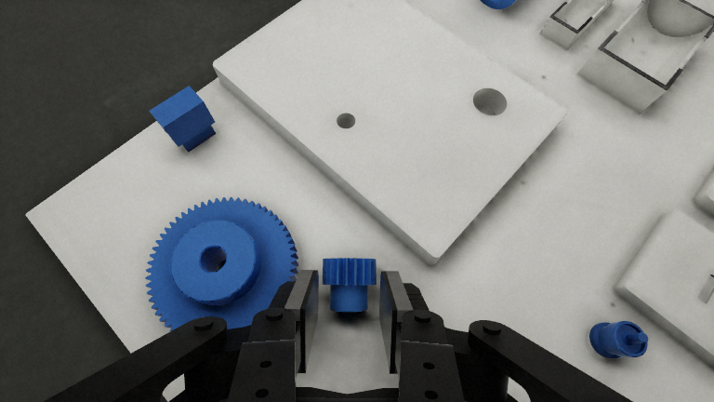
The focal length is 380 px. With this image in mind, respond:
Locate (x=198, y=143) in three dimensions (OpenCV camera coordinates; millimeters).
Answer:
(-80, -29, 191)

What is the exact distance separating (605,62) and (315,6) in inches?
6.27

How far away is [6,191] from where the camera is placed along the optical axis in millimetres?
187

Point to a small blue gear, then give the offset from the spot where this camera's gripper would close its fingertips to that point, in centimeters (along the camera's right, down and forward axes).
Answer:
[338,272], offset (-0.4, -1.1, -0.2)

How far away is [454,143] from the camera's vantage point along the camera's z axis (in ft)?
0.587

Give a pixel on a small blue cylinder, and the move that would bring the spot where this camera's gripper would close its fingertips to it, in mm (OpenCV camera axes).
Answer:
(609, 347), offset (103, 19, 0)

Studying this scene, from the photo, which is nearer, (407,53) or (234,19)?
(407,53)

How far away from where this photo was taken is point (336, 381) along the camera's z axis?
151 mm

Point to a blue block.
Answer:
[183,127]

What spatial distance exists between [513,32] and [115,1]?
249 mm

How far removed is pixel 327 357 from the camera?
0.154 meters

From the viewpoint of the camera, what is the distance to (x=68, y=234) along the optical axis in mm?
173

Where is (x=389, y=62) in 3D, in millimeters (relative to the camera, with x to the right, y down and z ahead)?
(17, -72, 197)

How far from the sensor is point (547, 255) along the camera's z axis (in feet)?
0.567

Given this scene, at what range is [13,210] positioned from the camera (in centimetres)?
18.3

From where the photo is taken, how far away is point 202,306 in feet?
0.498

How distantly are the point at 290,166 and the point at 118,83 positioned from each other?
117 mm

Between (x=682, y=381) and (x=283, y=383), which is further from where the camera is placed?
(x=682, y=381)

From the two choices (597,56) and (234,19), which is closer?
(597,56)

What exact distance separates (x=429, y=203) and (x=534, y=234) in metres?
0.054
